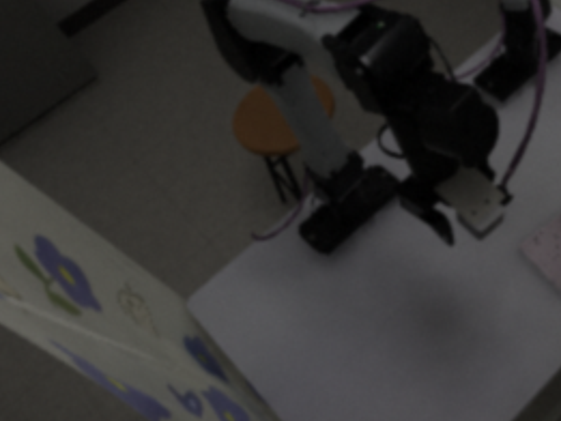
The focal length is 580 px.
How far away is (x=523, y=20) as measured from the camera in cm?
99.0

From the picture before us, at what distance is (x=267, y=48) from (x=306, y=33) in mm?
159

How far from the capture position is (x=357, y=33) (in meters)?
0.597

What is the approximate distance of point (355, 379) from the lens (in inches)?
35.94

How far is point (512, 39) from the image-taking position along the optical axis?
103.1 centimetres

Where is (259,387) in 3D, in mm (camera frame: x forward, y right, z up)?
(977, -30, -294)

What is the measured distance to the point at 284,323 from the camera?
3.376 feet

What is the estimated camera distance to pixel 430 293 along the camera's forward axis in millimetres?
944

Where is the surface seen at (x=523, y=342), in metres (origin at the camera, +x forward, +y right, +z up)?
(0.827, 0.375, -0.204)

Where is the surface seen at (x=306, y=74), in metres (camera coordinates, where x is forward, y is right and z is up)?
(0.822, 0.043, 0.181)

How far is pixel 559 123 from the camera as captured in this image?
1034 mm

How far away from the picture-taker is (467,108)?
521mm

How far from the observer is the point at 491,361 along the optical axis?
32.75 inches
